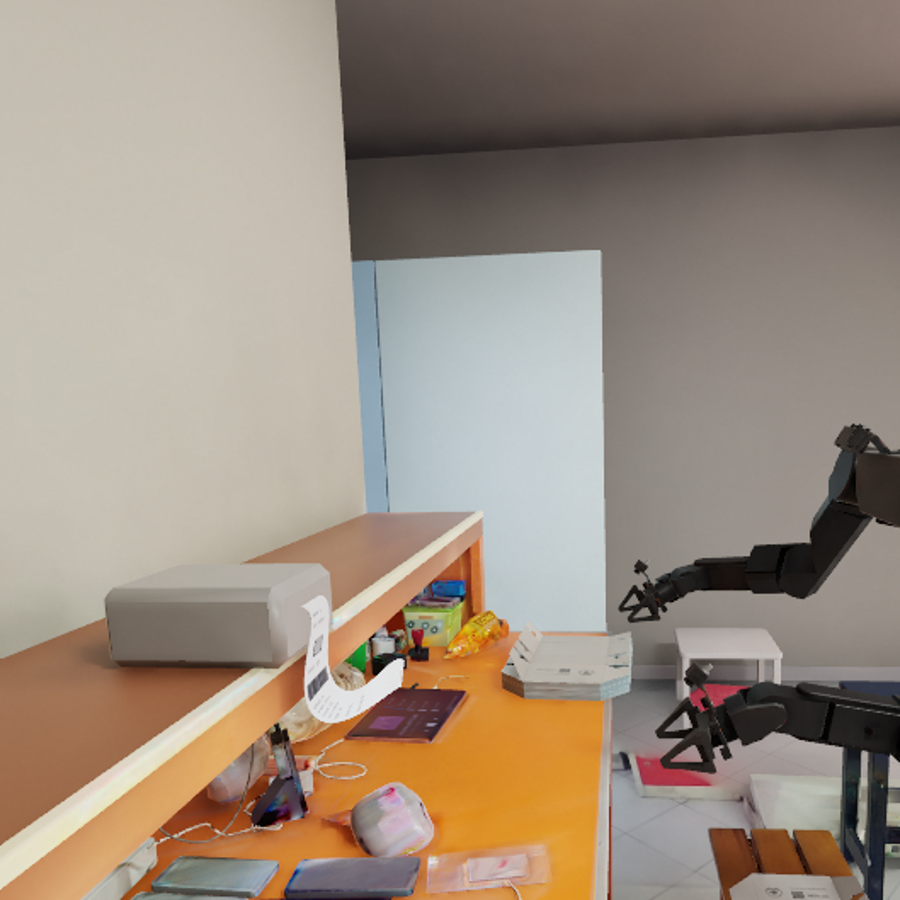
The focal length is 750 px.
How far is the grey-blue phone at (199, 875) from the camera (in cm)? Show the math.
Physical size ≈ 15.3 cm
Endpoints: (159, 873), (270, 879)
Size in pixels = sqrt((270 - 159)^2 + (879 - 873)^2) = 111 px
Distance from the camera = focal length * physical size / size in pixels = 750 * 15.3 / 111 = 103.4 cm
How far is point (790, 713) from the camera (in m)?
1.113
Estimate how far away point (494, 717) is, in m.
1.505
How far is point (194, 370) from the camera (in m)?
1.245
